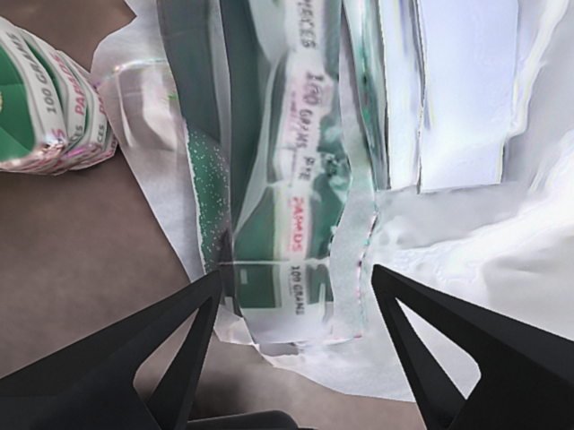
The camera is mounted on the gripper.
[request] What's the spacing between the jaw tips and point x=519, y=103?
a: 25.0 cm
b: 4.1 cm
c: 7.5 cm
d: 13.7 cm
[reply] a
[request] What's the spacing between the jaw tips and point x=155, y=56?
a: 39.7 cm
b: 19.8 cm
[reply] b
[request] What's the spacing between the jaw tips and point x=221, y=49?
a: 17.0 cm
b: 3.3 cm
c: 9.8 cm
d: 5.7 cm
[reply] a
